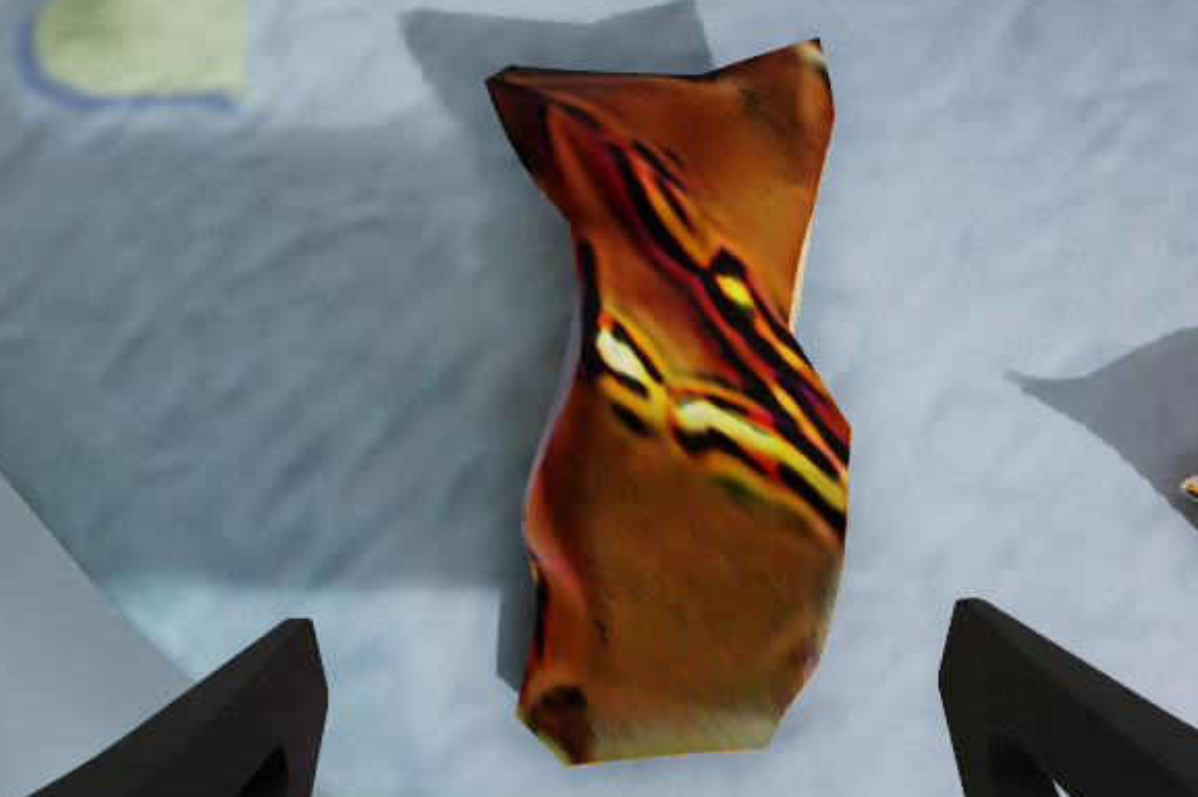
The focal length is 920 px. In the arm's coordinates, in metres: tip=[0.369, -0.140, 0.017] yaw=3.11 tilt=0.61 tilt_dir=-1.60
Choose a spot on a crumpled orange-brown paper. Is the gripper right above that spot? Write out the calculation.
Crumpled orange-brown paper: at (675, 399)
Spot straight below the gripper: (627, 617)
Error right in the picture ≈ 0.007 m
Error up in the picture ≈ 0.032 m
Picture right, in the arm's axes = (cos(yaw), sin(yaw)) = (cos(3.11), sin(3.11)) = (-1.000, 0.032)
Picture up, in the arm's axes = (-sin(yaw), cos(yaw)) = (-0.032, -1.000)
Move = error right · picture right + error up · picture up = 0.007 · (-1.000, 0.032) + 0.032 · (-0.032, -1.000) = (-0.008, -0.032) m
Target = tip + move = (0.369, -0.140) + (-0.008, -0.032) = (0.361, -0.172) m
Length of the move = √((-0.008)² + (-0.032)²) = 0.033 m
Lined up (within 0.02 m)? 0.033 ≥ 0.02, so no
